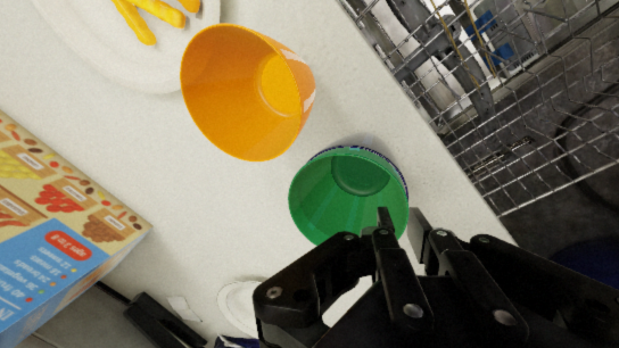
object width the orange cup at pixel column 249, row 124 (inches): 3.2
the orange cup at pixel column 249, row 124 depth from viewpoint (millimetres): 196
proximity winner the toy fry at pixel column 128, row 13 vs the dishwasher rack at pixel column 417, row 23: toy fry
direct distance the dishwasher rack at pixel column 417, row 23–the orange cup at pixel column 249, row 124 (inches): 15.7
